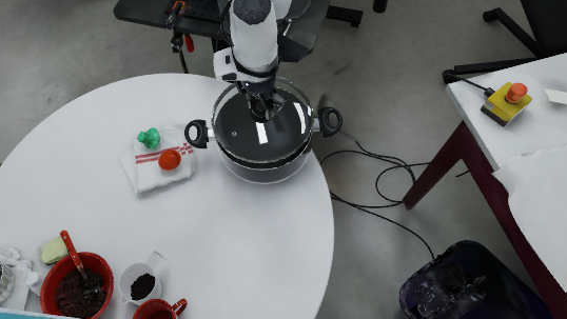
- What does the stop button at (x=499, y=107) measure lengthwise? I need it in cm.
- 11.6 cm
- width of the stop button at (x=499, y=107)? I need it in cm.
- 7.7 cm
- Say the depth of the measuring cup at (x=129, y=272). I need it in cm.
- 108.6 cm
